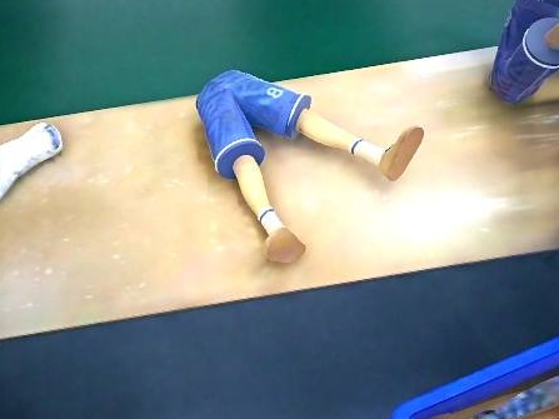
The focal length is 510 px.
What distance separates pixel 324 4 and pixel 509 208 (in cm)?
47.6

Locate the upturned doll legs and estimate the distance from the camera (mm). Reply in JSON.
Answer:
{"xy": [532, 28], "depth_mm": 618}

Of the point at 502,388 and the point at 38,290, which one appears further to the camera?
the point at 502,388

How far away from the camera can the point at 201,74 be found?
0.80 m

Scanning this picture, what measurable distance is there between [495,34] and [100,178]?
634mm

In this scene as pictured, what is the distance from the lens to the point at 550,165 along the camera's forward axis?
65.4 cm

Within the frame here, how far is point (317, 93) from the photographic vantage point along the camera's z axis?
0.75 metres

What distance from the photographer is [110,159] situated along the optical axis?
2.297 feet

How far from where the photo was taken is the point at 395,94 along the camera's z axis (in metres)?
0.74

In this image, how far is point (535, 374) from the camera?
666 mm

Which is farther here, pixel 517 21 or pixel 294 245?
pixel 517 21

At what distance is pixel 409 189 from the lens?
646mm

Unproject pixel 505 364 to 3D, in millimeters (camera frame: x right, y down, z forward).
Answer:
(263, 181, 605)

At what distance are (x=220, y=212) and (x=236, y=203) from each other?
0.93 inches

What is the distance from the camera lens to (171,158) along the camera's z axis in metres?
0.69

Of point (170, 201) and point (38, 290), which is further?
point (170, 201)

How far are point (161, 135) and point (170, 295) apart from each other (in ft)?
0.81

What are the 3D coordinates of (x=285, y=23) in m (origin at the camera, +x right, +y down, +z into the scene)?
(0.010, -0.311, 0.857)
